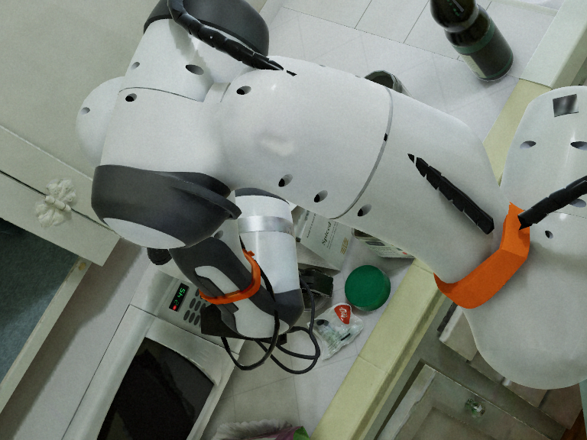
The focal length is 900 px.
Compute the depth of the dark bottle at pixel (x=458, y=28) in camera coordinates. Report lengths in metres. Number only.
Answer: 1.25
Compute the depth of pixel (x=267, y=179) in camera coordinates. Report lengths in metres. Number only.
Answer: 0.65
Compute the depth of the crumpled wrapper at pixel (x=326, y=326) in camera coordinates. Report lengths in metres. Number only.
Answer: 1.35
Compute the depth of pixel (x=117, y=321) in camera coordinates. Report lengths in metres. Number only.
Answer: 1.22
Compute the depth of pixel (x=294, y=292) in camera coordinates. Report lengths in metres. Number only.
Answer: 1.06
